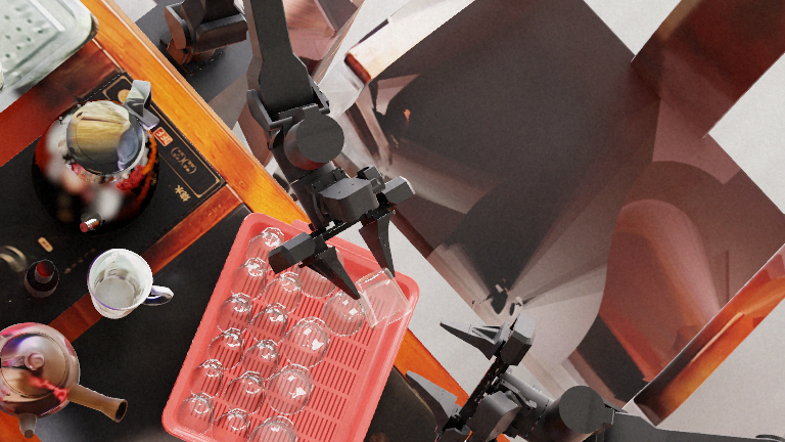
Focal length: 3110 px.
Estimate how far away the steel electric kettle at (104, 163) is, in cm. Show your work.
True size ≈ 16.6 cm
Endpoints: (35, 192), (156, 142)
Size in pixels = √((156 − 35)² + (192 − 142)²) = 131 px
Distance from the camera = focal length × true size ÷ size in pixels = 3110 × 16.6 ÷ 131 = 394.1 cm
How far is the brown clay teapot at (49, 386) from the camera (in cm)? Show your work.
True size ≈ 10.0 cm
Endpoints: (18, 417), (77, 359)
Size in pixels = √((77 − 18)² + (417 − 359)²) = 83 px
Distance from the camera = focal length × true size ÷ size in pixels = 3110 × 10.0 ÷ 83 = 374.7 cm
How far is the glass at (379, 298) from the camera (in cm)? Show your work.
True size ≈ 5.1 cm
Endpoints: (362, 307), (400, 288)
Size in pixels = √((400 − 362)² + (307 − 288)²) = 42 px
Distance from the camera = focal length × true size ÷ size in pixels = 3110 × 5.1 ÷ 42 = 377.6 cm
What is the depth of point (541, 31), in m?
4.409
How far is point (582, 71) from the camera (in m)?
4.404
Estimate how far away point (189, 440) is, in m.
3.747
